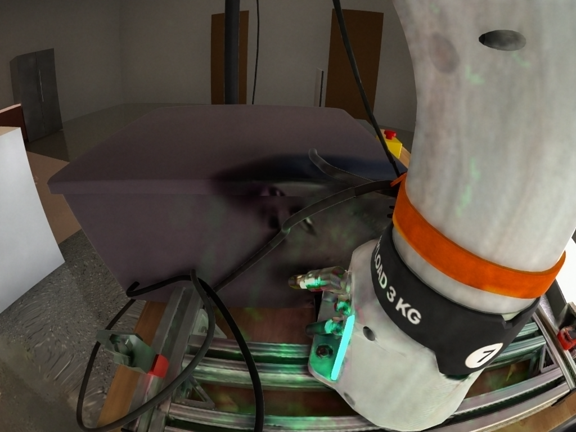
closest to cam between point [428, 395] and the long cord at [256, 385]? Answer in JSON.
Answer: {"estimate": "point [428, 395]"}
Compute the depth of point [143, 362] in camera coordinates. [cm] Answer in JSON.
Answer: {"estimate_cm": 17.7}
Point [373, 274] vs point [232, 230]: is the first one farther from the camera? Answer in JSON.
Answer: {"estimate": false}
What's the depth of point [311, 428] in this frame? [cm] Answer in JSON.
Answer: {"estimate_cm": 18.1}
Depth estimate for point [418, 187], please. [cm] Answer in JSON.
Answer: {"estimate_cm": 12.9}
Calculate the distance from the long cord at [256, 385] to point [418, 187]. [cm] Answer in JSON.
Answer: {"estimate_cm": 17.9}
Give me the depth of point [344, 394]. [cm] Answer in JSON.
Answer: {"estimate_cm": 20.0}
